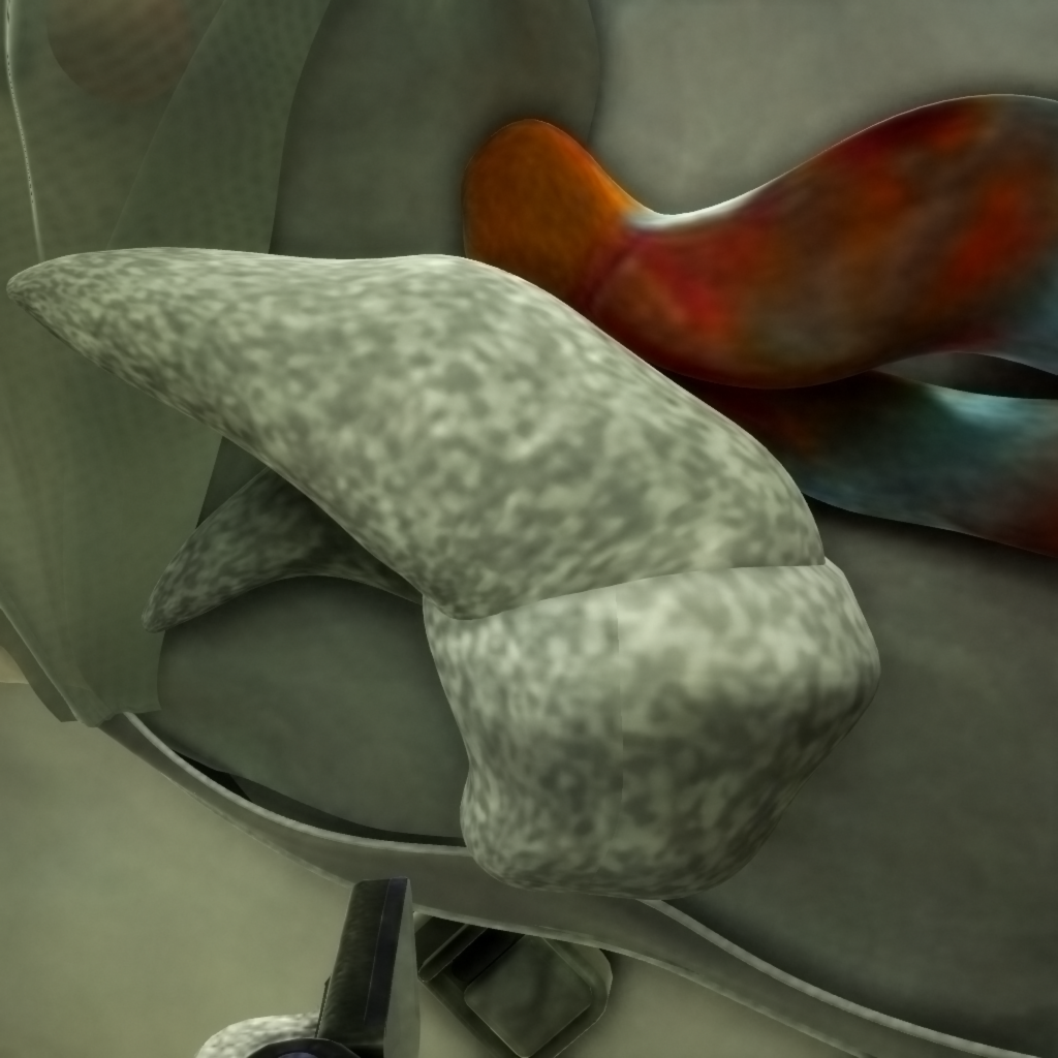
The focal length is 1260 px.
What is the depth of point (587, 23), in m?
0.233
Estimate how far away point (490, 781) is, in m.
0.209
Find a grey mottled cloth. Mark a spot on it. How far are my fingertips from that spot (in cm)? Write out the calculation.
Where the fingertips would meet: at (752, 891), depth ≈ 16.7 cm
Grey mottled cloth: at (581, 490), depth ≈ 19.4 cm
Ahead = object depth − fingertip depth = 19.4 − 16.7 = 2.7 cm
Right of the fingertips ≈ -2.2 cm
Down from the fingertips ≈ -5.4 cm
Straight-line distance = √(ahead² + right² + down²) = √(2.7² + (-2.2)² + (-5.4)²) = 6.4 cm
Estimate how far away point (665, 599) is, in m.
0.190
